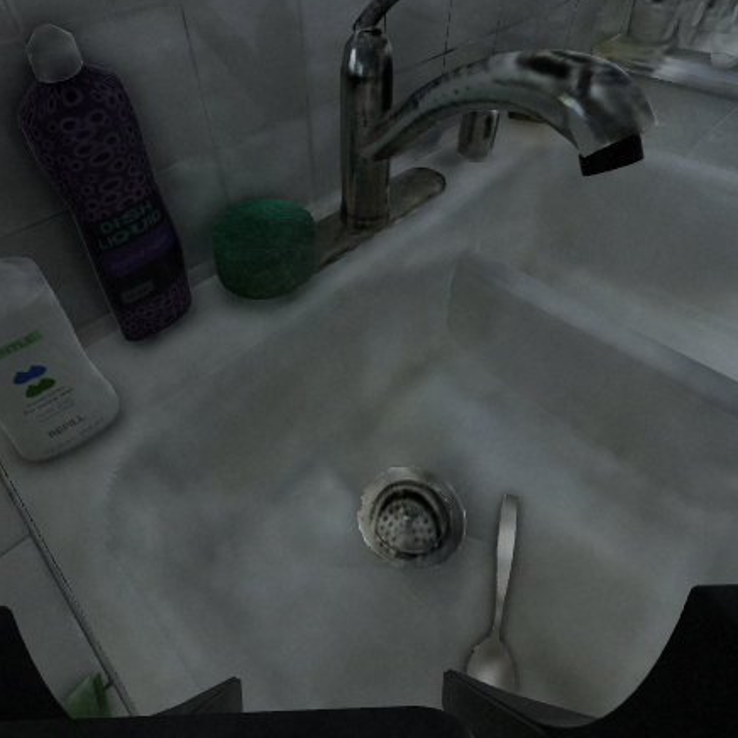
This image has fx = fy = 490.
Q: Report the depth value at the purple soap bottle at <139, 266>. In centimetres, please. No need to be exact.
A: 39 cm
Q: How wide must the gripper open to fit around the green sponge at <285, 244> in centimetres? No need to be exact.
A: 9 cm
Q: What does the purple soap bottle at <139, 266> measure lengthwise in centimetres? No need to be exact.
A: 23 cm
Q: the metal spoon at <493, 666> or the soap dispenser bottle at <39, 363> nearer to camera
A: The soap dispenser bottle
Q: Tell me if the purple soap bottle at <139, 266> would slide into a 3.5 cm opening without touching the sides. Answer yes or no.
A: No
